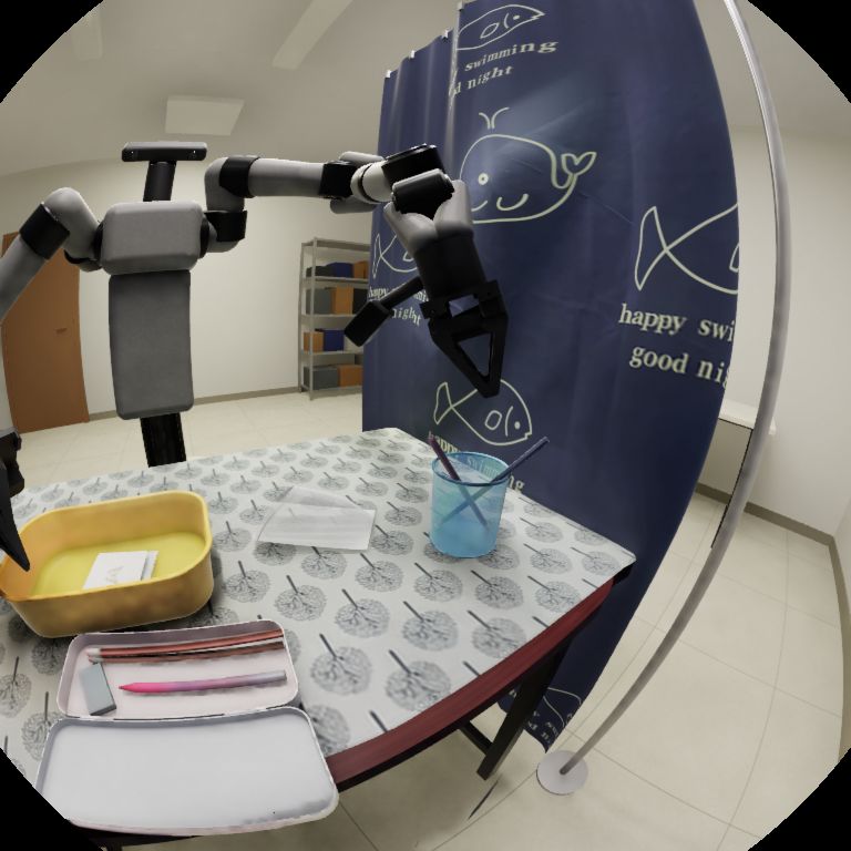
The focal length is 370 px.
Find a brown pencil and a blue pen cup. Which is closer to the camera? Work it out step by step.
Brown pencil: at (203, 655), depth ≈ 21.8 cm
Blue pen cup: at (457, 512), depth ≈ 38.2 cm
Compare the depths: 21.8 < 38.2
Closer to the camera: brown pencil
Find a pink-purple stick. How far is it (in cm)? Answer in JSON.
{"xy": [131, 687], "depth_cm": 16.3}
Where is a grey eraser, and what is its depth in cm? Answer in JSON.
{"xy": [95, 673], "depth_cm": 15.9}
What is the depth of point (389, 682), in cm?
23.6
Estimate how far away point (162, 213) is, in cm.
45.3
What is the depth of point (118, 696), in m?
0.15
